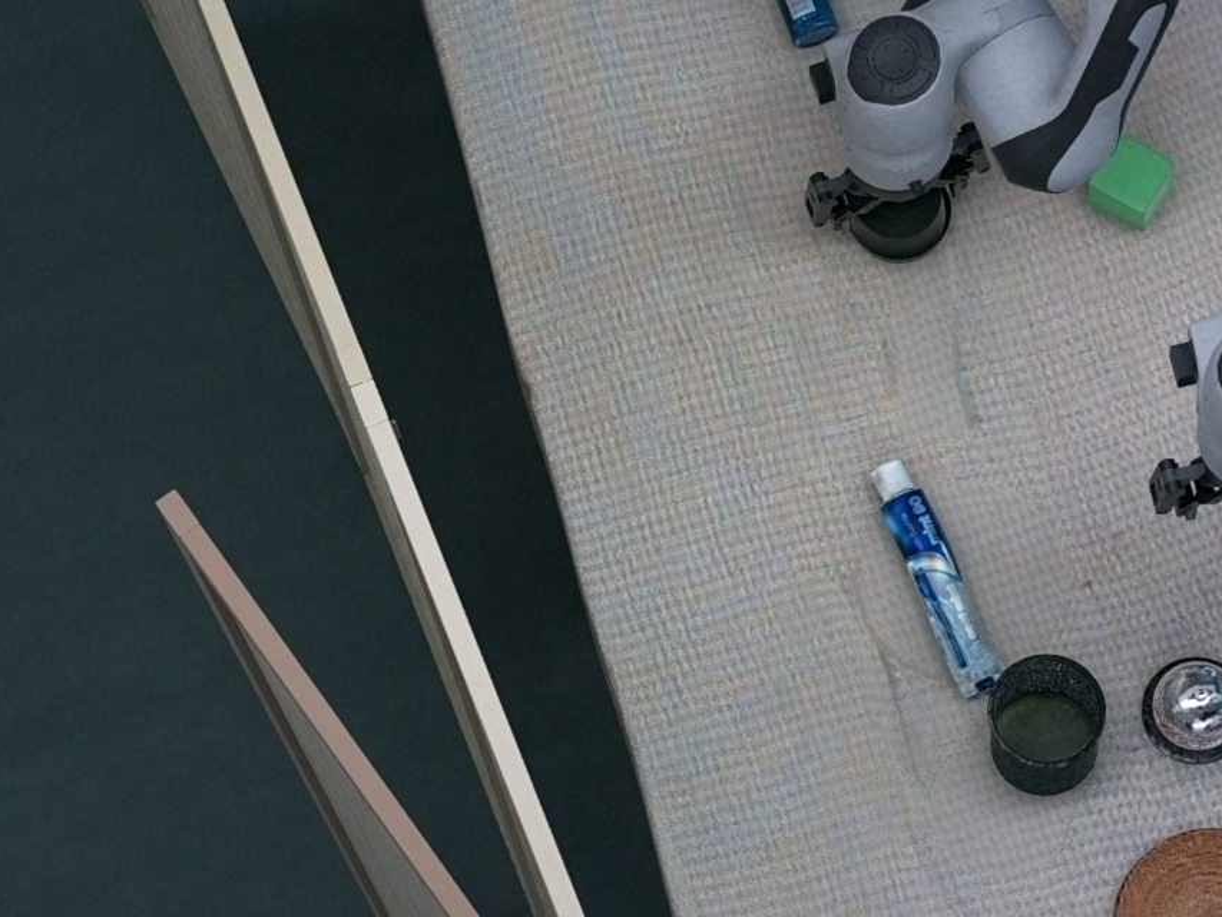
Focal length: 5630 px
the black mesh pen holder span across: 0.09m.
